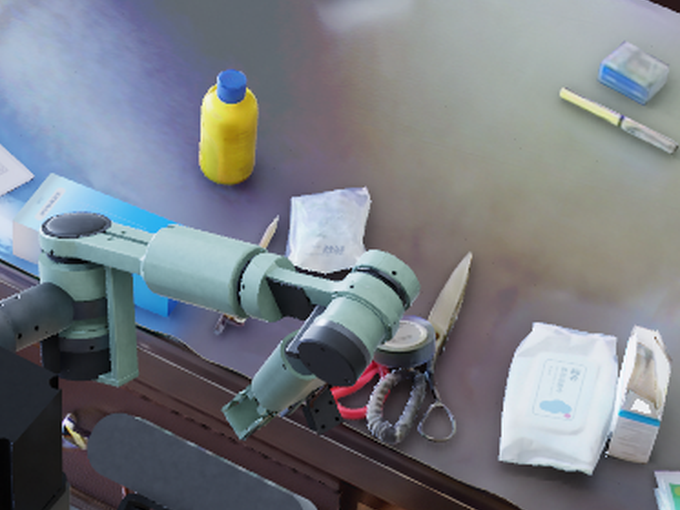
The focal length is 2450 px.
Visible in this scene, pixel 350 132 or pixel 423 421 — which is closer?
pixel 423 421

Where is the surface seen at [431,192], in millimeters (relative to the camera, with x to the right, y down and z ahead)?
(96, -66, 2577)

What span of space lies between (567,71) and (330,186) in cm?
33.2

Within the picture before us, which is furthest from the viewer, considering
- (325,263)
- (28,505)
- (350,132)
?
(350,132)

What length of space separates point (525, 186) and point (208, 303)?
2.137ft

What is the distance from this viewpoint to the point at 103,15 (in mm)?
2729

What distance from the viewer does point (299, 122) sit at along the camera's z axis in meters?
2.634

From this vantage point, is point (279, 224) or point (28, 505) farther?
point (279, 224)

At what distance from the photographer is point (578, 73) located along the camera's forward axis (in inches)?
107.24

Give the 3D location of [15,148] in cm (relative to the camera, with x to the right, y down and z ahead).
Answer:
(-34.0, -11.2, 257.4)

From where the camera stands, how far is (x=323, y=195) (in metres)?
2.525

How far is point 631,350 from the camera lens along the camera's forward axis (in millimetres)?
2326

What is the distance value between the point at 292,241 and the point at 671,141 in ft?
1.463

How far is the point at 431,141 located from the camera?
2.630m

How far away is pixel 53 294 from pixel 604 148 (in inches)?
30.21

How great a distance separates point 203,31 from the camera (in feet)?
8.935

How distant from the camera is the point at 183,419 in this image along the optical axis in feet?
8.204
